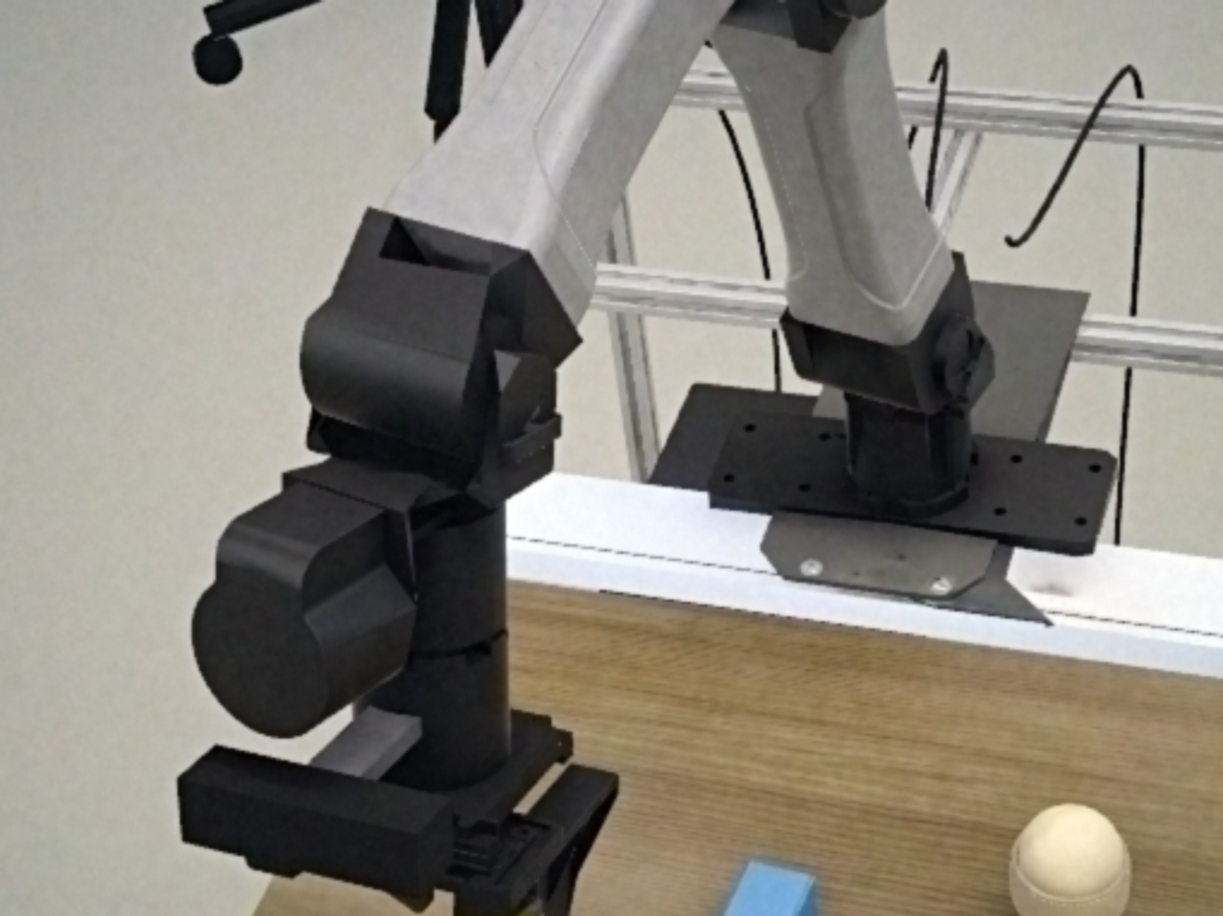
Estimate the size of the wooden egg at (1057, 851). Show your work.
Physical size ≈ 4.0 cm
Opposite edges: (1019, 851), (1121, 851)
Apparent size = 1121 − 1019 = 102 px
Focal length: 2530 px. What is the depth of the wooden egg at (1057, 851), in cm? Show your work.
Distance from the camera = focal length × physical size ÷ apparent size = 2530 × 4.0 ÷ 102 = 99.2 cm
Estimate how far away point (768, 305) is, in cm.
141.6
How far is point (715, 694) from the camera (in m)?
1.179
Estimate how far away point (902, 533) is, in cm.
125.6
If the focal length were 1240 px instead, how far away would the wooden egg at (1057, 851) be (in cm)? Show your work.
Distance from the camera = focal length × physical size ÷ apparent size = 1240 × 4.0 ÷ 102 = 48.6 cm
